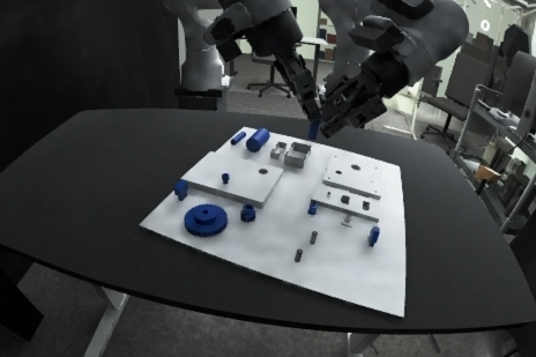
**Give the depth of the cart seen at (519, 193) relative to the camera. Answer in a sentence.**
The distance from the camera to the cart seen at (519, 193) comes out to 79.7 cm.

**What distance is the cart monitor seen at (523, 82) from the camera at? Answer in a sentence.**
Measured from the camera, the cart monitor seen at (523, 82) is 70.2 cm away.

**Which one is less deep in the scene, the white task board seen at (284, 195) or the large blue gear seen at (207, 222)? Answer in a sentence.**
When the white task board seen at (284, 195) and the large blue gear seen at (207, 222) are compared by distance to the camera, the closer is the large blue gear.

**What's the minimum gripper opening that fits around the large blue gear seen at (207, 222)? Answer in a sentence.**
The real-world width of the large blue gear seen at (207, 222) is close to 6.2 cm.

